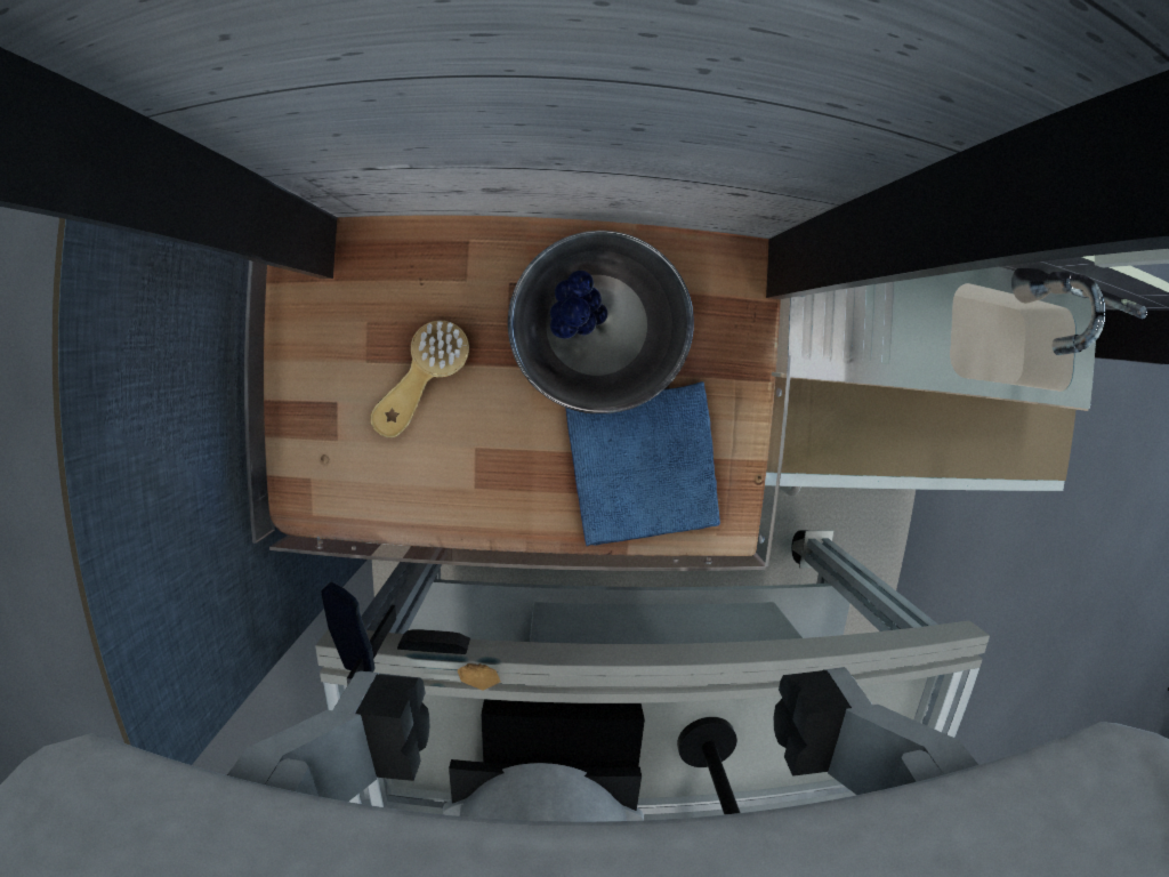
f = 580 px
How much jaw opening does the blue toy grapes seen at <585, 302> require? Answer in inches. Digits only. 1.5
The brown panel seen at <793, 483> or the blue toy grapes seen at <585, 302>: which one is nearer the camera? blue toy grapes
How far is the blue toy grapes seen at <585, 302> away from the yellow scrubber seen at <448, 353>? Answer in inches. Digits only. 3.9
